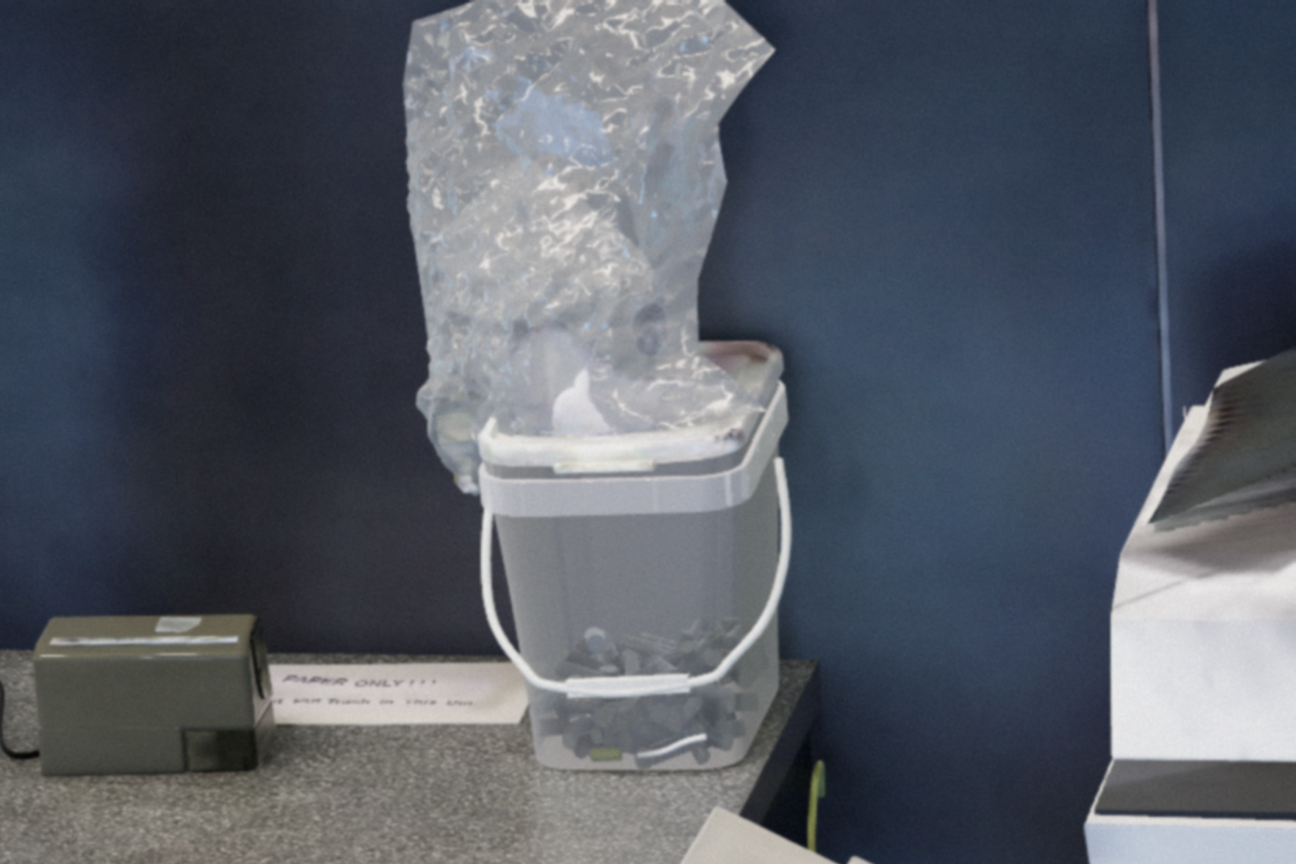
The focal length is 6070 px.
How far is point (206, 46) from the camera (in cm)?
439.9
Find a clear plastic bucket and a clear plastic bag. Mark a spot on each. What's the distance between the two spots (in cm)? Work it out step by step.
Clear plastic bucket: at (662, 662), depth ≈ 421.5 cm
Clear plastic bag: at (567, 263), depth ≈ 420.1 cm
Difference across the image ≈ 28.4 cm
Depth difference = 421.5 - 420.1 = 1.4 cm
Total distance = √(difference across the image² + depth difference²) = √(28.4² + 1.4²) = 28.4 cm
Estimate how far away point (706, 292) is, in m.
4.371
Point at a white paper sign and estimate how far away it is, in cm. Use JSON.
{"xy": [415, 685], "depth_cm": 444.8}
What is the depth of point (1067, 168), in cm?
427.8
